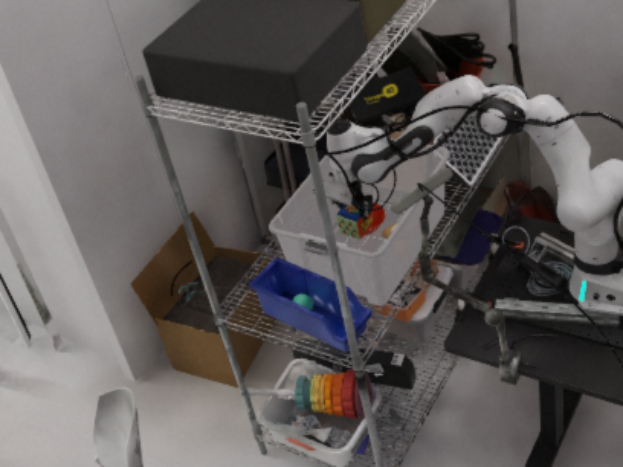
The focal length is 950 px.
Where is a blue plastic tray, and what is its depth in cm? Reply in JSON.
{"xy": [272, 287], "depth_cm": 297.6}
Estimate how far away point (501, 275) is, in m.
2.829
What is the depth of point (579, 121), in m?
3.543
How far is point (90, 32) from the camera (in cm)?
321.9
